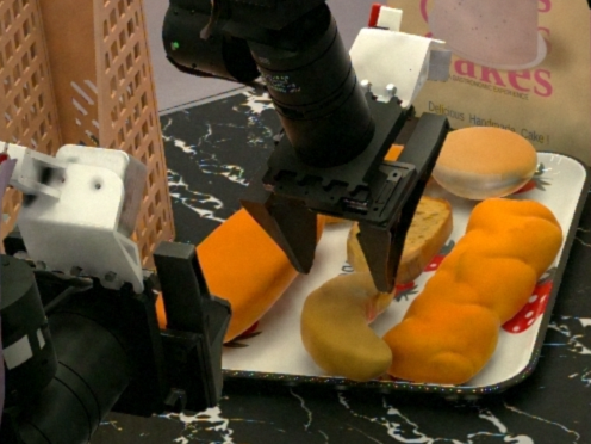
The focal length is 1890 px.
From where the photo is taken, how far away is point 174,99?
174.5cm

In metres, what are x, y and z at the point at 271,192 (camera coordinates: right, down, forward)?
(-0.017, -0.020, 1.282)

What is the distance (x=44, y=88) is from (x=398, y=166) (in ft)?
1.051

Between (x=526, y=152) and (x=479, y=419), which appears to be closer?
(x=479, y=419)

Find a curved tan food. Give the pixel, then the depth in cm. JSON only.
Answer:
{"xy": [334, 301], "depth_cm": 130.5}

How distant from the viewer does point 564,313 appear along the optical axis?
53.05 inches

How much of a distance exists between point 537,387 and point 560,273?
0.405 ft

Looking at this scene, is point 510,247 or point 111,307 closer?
point 111,307

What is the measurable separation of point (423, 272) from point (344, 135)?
0.208 m

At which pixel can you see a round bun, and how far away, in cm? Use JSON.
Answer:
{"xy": [504, 172], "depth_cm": 146.2}

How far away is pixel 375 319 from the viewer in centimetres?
135.3

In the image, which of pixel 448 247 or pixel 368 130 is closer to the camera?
pixel 368 130

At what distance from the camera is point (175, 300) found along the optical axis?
0.993 meters

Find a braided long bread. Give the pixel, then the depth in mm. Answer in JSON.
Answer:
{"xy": [481, 261], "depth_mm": 1337}

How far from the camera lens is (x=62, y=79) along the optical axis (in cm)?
144.4

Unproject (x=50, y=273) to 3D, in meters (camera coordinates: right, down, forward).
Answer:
(-0.118, 0.025, 0.913)

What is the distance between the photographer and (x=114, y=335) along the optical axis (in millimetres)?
974

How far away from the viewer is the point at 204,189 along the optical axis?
1.567m

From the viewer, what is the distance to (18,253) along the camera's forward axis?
1.001 metres

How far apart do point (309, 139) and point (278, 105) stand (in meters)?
0.030
